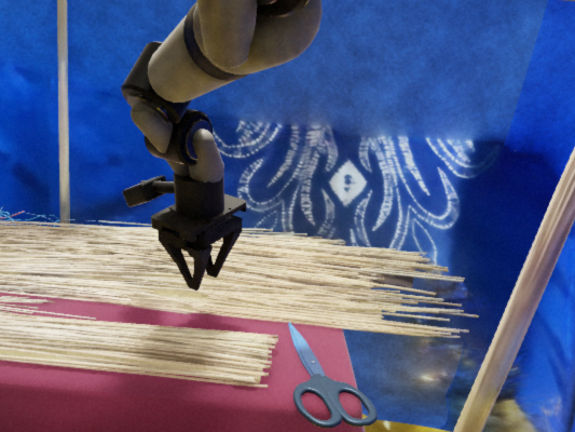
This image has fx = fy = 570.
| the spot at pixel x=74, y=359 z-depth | 618 millimetres |
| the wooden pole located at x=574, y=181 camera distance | 728 millimetres |
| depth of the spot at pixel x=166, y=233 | 655 millimetres |
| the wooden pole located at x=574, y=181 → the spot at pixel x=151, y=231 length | 601 millimetres |
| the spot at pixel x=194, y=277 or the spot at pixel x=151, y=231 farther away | the spot at pixel x=151, y=231 |
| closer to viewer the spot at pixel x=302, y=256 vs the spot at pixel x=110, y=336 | the spot at pixel x=110, y=336 |
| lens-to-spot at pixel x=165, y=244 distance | 665 millimetres |
